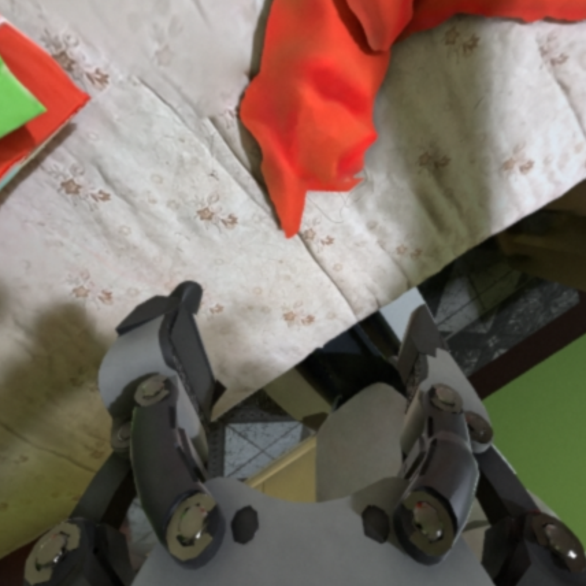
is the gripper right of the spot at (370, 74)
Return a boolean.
false

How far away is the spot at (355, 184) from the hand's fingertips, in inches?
8.2 inches

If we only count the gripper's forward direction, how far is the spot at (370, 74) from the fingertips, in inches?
8.1 inches

